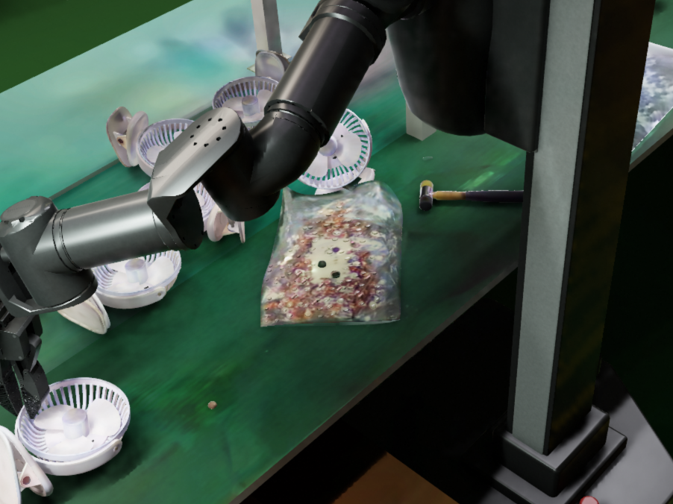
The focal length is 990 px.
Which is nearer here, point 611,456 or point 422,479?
point 422,479

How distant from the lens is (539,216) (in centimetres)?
147.1

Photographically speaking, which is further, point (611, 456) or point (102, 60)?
point (102, 60)

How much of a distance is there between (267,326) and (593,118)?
0.591 metres

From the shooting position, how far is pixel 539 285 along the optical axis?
5.093ft

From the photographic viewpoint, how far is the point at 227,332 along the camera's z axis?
1.562 m

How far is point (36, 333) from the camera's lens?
129.2 cm

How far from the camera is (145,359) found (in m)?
1.530

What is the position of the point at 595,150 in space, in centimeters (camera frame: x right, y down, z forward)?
(36.0, -14.1, 137.4)

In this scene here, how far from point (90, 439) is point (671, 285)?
180.2 centimetres

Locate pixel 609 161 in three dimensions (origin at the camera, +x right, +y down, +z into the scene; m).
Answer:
(0.394, -0.131, 1.426)

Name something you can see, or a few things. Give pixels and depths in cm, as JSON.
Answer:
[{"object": "dark handled hammer", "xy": [427, 191], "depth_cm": 176.3}, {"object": "white fan", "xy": [98, 435], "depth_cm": 136.5}]

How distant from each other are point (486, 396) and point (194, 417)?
2.615 ft

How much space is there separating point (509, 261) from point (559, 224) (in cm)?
21.0

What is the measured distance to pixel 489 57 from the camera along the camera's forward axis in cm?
135.5

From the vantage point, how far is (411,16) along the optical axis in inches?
50.71

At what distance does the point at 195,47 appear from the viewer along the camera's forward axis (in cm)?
225.5

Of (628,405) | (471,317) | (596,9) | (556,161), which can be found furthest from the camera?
(471,317)
